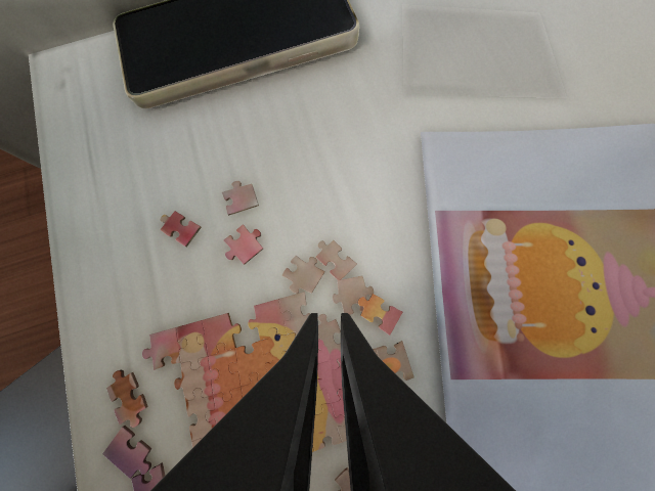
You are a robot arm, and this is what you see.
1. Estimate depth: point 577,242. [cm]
Looks like 16.3 centimeters.
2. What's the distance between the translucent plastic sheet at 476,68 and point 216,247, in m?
That's roughly 0.215 meters.
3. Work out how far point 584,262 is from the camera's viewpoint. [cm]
Approximately 16.0 centimeters.
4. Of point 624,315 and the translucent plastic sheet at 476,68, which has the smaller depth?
Point 624,315 is in front.
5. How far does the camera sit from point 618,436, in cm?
About 13.9 centimeters.
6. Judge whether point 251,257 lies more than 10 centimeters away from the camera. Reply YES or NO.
YES.
